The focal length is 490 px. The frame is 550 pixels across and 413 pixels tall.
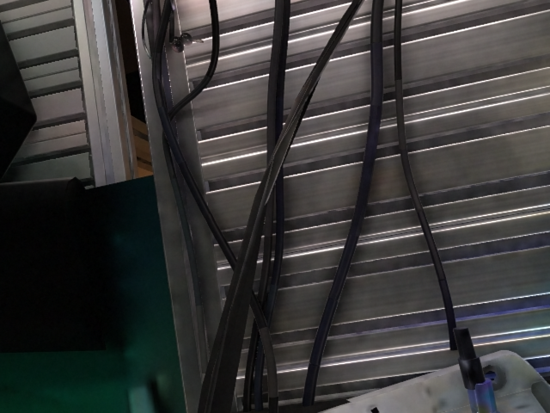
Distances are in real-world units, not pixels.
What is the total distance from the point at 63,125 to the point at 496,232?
372mm

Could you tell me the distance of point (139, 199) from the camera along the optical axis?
1.392ft

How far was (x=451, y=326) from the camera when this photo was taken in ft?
0.980

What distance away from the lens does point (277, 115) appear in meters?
0.354

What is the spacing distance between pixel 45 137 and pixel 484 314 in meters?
0.394

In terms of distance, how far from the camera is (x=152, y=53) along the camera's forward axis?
383 mm

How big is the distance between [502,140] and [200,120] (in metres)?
0.218

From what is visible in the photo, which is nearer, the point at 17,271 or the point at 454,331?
the point at 454,331

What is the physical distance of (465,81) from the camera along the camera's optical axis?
35.6cm

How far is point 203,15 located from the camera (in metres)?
0.386

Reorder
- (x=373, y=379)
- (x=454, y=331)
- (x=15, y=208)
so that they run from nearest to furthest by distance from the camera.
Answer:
(x=454, y=331) → (x=373, y=379) → (x=15, y=208)

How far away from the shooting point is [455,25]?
14.21 inches

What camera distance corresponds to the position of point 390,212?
0.348 m

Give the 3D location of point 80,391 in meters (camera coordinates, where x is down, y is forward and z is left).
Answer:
(0.156, 0.418, 0.165)

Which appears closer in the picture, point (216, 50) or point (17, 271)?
point (216, 50)

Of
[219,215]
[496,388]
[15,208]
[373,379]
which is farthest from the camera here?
[15,208]

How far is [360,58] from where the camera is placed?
361 mm

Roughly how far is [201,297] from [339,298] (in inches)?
3.97

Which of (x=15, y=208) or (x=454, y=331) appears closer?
(x=454, y=331)

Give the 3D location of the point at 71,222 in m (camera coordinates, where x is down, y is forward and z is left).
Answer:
(0.014, 0.433, 0.179)

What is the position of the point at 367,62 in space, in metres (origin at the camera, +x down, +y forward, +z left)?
(-0.105, 0.360, -0.068)

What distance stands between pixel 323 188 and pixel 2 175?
10.84 inches

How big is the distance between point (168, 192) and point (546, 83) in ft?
0.921
